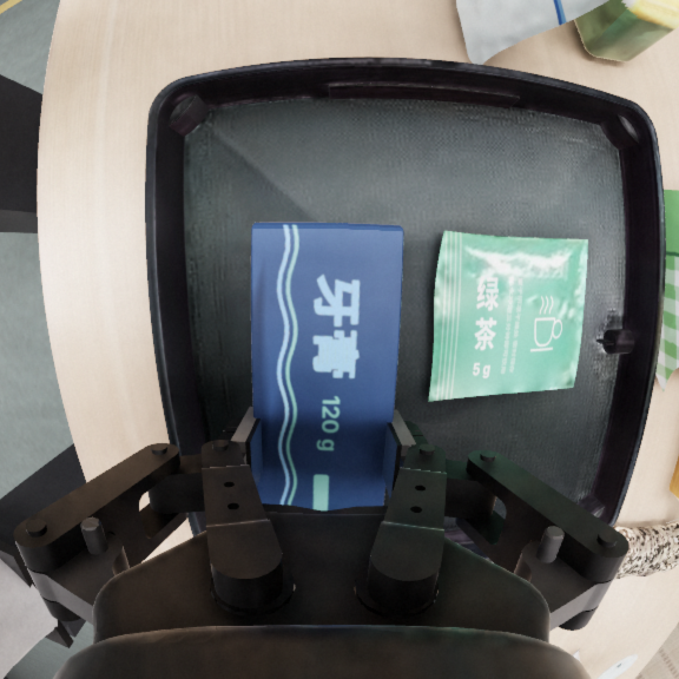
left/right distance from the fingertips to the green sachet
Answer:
For the fingers to line up with the green sachet, the hand should shift 8.8 cm to the right.
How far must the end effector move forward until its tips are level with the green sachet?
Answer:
The remaining forward travel before the fingers are even with the green sachet is 4.2 cm.
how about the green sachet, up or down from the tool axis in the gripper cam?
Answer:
To face the green sachet head-on, the arm should shift in its camera frame up.
